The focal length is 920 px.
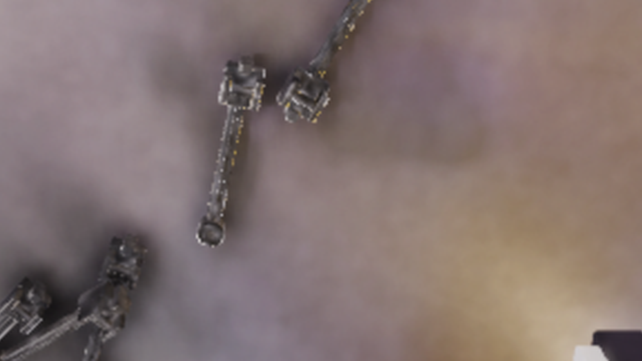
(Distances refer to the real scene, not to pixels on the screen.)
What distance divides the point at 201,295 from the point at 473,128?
85mm

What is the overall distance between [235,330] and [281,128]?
2.39 inches

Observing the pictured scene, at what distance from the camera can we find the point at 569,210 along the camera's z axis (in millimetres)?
246

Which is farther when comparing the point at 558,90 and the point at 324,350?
the point at 324,350

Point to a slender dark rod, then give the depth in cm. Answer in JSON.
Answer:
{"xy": [248, 79], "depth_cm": 22.1}

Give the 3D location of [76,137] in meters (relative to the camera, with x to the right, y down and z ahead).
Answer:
(-0.062, -0.011, 0.230)

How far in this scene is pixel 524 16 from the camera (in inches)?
8.87

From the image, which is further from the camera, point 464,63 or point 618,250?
point 618,250

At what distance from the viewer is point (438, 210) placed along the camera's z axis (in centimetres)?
24.4

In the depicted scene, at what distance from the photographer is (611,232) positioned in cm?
25.0

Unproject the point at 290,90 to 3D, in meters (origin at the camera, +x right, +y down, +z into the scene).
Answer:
(-0.007, -0.021, 0.218)

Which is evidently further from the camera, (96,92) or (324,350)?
(324,350)

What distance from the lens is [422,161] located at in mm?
239

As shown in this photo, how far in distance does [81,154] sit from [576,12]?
128 millimetres

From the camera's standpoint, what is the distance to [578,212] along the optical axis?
247mm

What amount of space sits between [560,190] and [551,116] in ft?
0.07

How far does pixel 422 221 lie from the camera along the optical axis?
0.24 meters

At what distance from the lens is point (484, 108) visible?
23.4 cm
